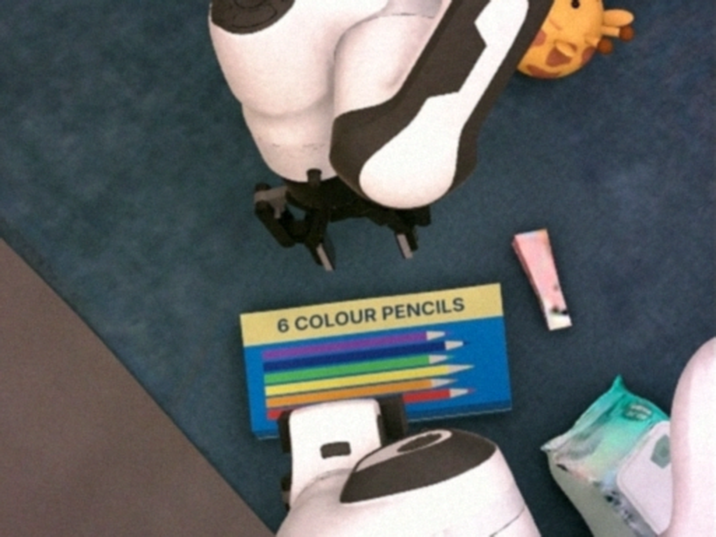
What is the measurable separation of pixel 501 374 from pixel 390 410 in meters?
0.246

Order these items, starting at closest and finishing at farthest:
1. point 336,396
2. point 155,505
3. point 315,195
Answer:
point 315,195 → point 336,396 → point 155,505

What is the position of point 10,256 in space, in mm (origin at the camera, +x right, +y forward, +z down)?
(-390, 2902, -13)

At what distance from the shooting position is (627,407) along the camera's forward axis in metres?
2.084

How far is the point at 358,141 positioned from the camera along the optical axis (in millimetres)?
1740

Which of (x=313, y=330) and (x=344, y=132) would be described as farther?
(x=313, y=330)

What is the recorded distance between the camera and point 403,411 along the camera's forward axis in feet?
6.124

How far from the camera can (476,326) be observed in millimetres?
2087

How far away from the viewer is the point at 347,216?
1.997m

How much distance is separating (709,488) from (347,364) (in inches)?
19.77

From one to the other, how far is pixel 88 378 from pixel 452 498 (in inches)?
48.11

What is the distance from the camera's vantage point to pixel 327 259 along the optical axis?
2.048m

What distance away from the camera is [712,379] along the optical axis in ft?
5.328

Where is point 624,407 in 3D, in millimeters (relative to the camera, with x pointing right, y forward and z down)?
(215, 2086, 112)

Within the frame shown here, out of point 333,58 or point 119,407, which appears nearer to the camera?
point 333,58

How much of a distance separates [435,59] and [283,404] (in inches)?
18.82

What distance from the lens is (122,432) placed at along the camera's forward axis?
2865mm
